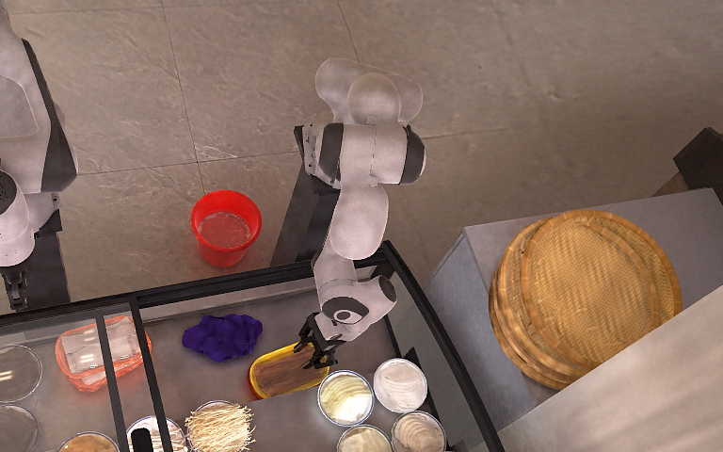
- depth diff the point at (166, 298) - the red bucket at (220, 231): -3.1 ft.
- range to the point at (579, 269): 6.7 ft.
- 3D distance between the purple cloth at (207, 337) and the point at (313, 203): 1.5 ft.
